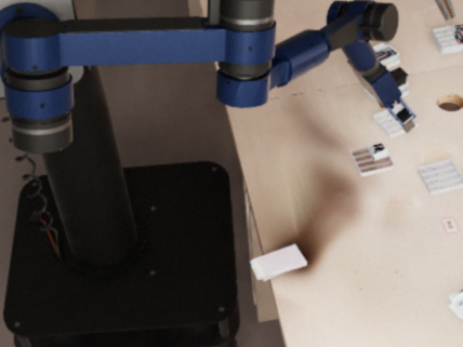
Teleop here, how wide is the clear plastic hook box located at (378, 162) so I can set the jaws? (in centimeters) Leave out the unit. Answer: 7
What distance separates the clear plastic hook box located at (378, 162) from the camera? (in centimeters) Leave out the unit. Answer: 175
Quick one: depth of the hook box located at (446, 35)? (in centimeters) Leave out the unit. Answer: 196
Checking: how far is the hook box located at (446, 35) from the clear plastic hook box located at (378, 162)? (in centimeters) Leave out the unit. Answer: 39
